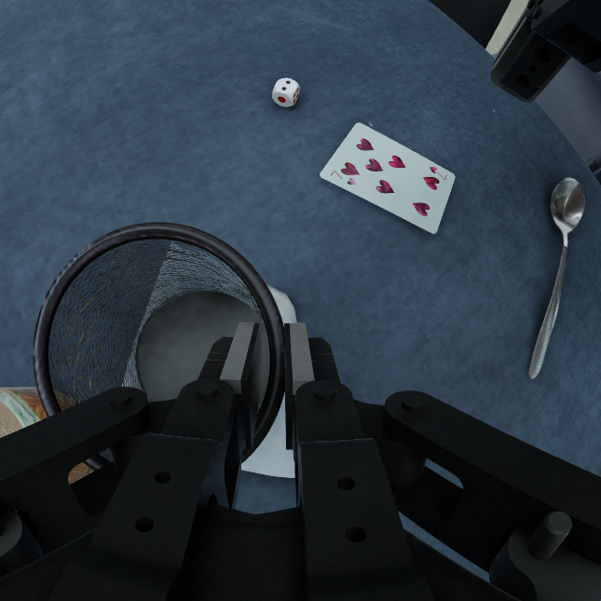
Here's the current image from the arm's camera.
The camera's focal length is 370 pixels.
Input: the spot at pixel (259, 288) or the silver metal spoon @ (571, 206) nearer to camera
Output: spot at pixel (259, 288)
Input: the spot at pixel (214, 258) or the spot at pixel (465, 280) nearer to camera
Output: spot at pixel (214, 258)
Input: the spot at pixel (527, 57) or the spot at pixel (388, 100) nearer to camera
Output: spot at pixel (527, 57)
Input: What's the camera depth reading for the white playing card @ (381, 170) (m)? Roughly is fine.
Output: 0.25
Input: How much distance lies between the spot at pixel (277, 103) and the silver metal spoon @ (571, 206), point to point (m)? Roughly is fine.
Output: 0.26
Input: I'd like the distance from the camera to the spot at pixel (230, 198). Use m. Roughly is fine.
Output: 0.24
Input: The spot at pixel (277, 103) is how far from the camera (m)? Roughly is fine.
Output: 0.26
